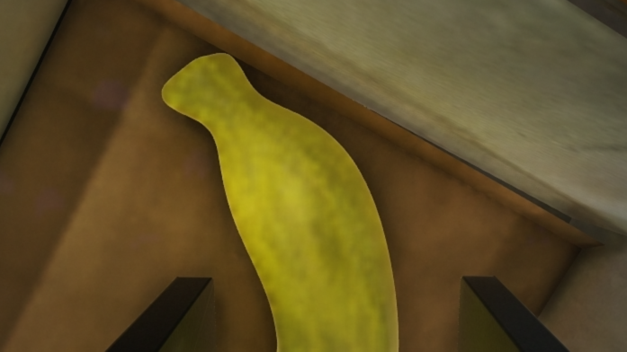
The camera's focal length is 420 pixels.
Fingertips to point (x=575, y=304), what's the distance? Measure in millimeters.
78 millimeters
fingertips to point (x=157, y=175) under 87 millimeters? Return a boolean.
true
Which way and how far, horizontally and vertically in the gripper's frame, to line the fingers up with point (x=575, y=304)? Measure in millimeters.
right by 70 millimeters, down by 14 millimeters
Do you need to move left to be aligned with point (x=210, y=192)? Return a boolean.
true
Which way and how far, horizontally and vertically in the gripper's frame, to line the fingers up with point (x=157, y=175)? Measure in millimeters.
left by 40 millimeters, up by 28 millimeters
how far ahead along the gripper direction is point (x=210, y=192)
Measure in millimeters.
12 millimeters
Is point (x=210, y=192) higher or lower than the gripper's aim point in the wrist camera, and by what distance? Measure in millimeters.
up by 23 millimeters
